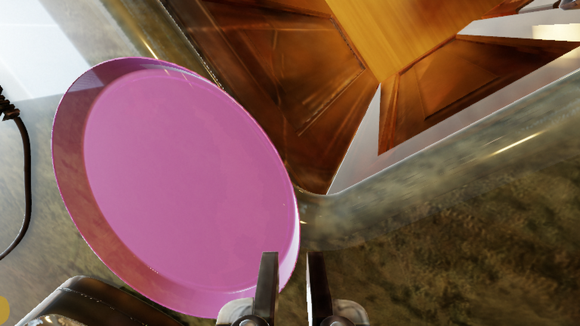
How far ahead along the tool axis is the purple plate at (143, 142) from the TCP?
Answer: 9.0 centimeters more.
Estimate how much forward motion is left before the fingertips draw level with the spot at (336, 258).
Answer: Roughly 5.3 centimeters.
What translation, sideways and vertical only, points the jaws at the purple plate?
Answer: Shift it 10.0 centimeters left and 3.4 centimeters up.
I'm trying to aim at the spot at (381, 278) — tell me the sideways and up/down shift.
Answer: Jog 5.5 centimeters right and 4.1 centimeters down.
Quick one: depth of the spot at (496, 272)?
Answer: It's about 17.2 centimeters away.
How far to the left or right of where the gripper is pointing is the spot at (496, 272)?
Answer: It comes to 11.0 centimeters right.
How much more must the gripper move forward for its fingers to be level with the spot at (381, 278)?
Answer: 4.5 centimeters in the pointing direction.
Should the TCP slide left or right to align with the spot at (336, 258)?
Answer: For the spot at (336, 258), it's right.
